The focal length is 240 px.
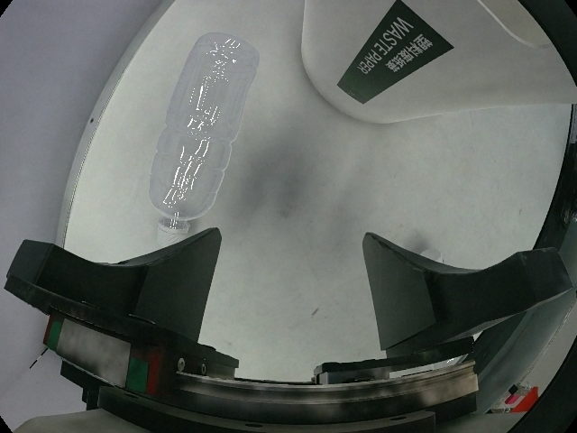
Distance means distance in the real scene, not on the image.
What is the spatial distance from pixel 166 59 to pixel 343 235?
287mm

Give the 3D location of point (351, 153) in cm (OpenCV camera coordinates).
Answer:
(6.6, -6.6, 24.4)

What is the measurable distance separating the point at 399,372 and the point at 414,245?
0.23 meters

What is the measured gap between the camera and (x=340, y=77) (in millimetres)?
155

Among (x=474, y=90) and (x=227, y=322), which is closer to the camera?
(x=474, y=90)

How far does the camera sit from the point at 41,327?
0.26 meters

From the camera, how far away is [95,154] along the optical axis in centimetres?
22.6

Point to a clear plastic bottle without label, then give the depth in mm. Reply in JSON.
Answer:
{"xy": [191, 170], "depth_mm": 181}

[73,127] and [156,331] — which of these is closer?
[156,331]

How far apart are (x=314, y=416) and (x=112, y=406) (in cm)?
3.0

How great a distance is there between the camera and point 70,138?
214 millimetres

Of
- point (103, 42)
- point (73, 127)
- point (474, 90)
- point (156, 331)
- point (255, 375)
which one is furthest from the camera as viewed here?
point (255, 375)

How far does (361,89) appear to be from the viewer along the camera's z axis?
15.1cm

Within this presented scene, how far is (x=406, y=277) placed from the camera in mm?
87

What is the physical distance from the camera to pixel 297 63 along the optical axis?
22.1cm

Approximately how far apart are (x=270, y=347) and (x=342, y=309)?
0.11 meters

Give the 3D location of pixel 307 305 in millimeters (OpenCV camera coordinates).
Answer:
(23, 108, 279)

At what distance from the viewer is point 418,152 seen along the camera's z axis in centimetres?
24.6
